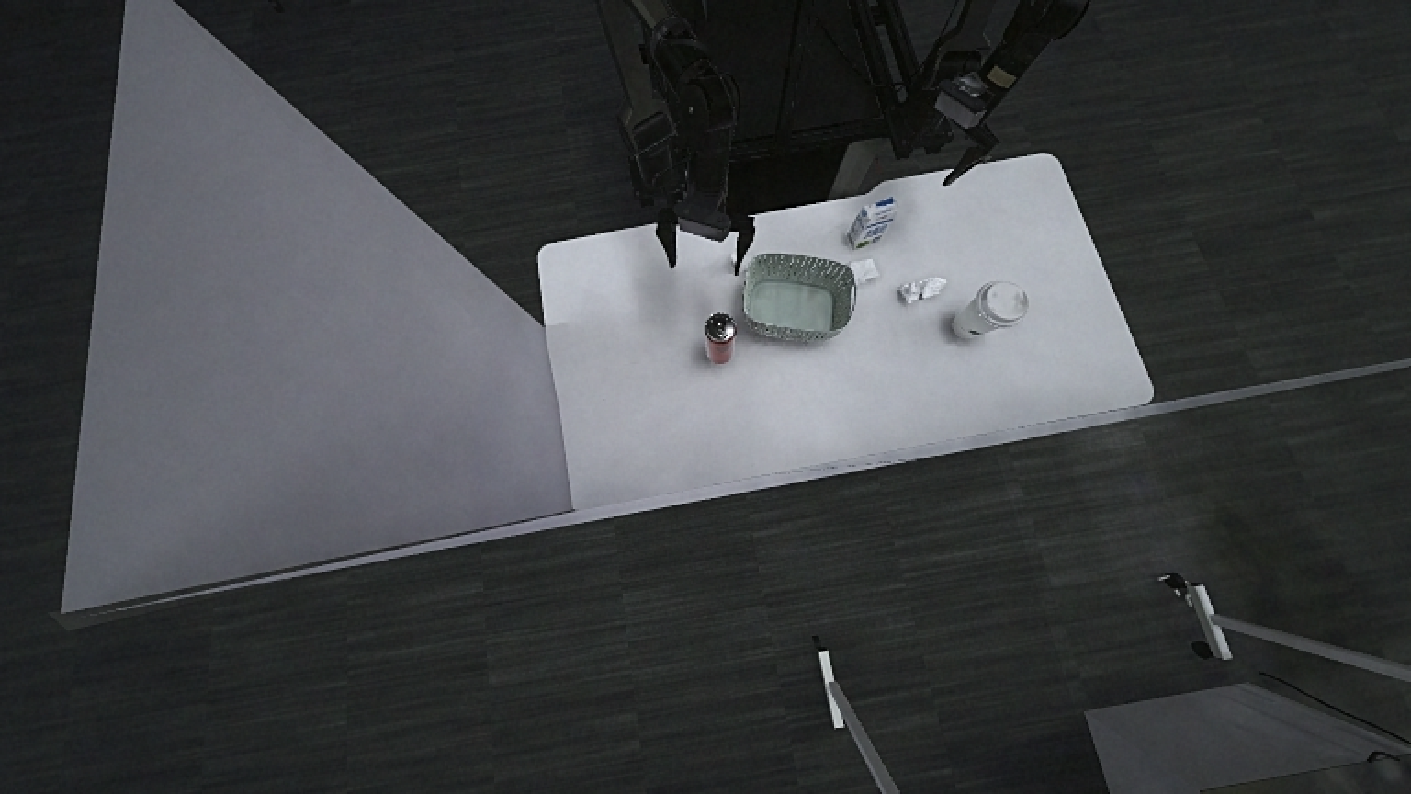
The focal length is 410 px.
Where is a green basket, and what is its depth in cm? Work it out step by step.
Position in the image: (774, 315)
Opposite edges: (795, 339), (803, 255)
Apparent size = √((803 − 795)² + (339 − 255)²) = 84 px
True size ≈ 17.2 cm
Depth = focal length × true size / apparent size = 410 × 17.2 / 84 = 84.0 cm
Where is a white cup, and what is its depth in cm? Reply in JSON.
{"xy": [982, 317], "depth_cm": 76.2}
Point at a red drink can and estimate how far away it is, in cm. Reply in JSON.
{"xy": [724, 348], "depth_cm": 76.7}
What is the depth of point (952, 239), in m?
0.917
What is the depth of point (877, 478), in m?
1.543
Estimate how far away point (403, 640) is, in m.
1.480
